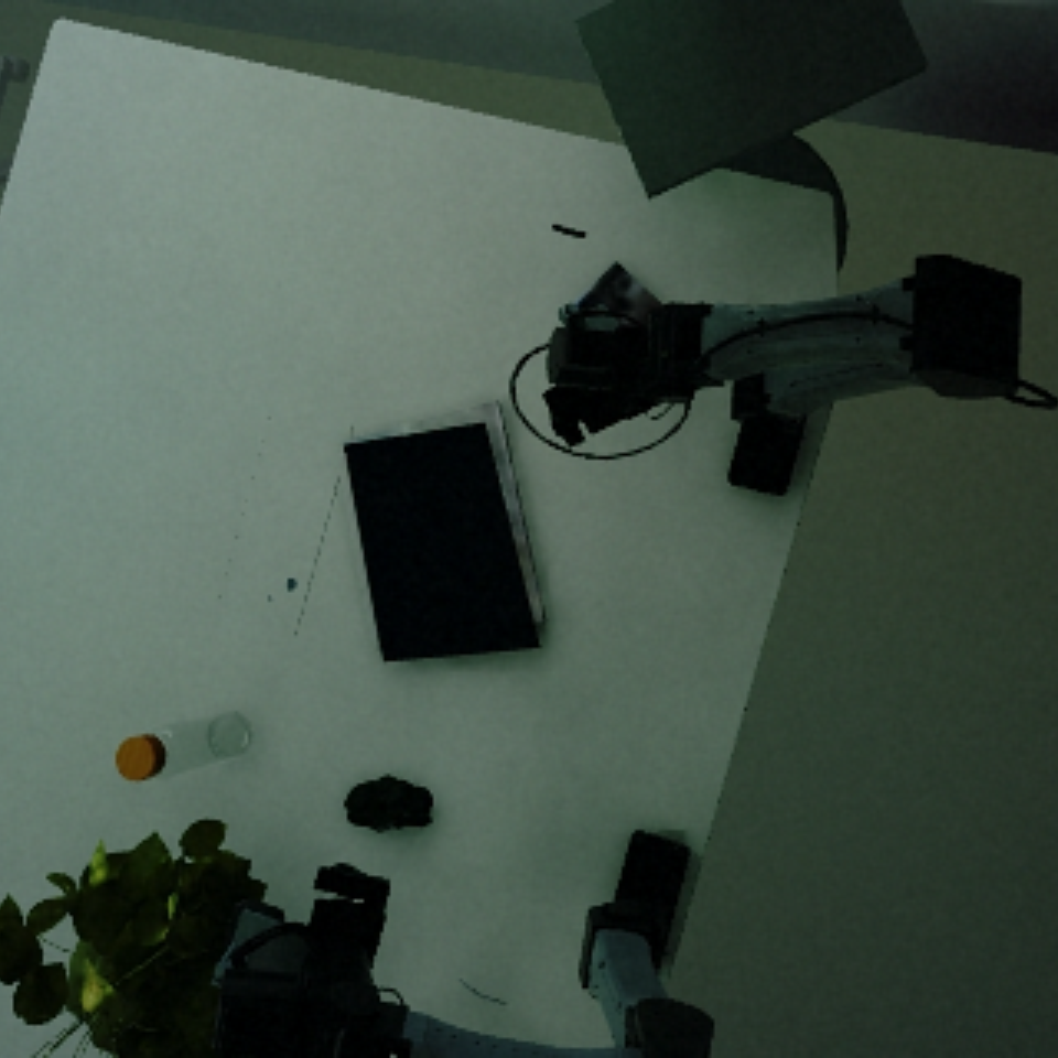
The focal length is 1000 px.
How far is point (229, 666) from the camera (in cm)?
132.7
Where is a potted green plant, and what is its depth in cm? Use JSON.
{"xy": [153, 917], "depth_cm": 106.7}
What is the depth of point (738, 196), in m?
1.223
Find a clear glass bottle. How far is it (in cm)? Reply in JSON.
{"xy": [206, 738], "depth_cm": 119.8}
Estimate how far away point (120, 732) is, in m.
1.355
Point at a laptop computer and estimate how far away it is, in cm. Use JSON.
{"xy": [438, 590], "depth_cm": 124.7}
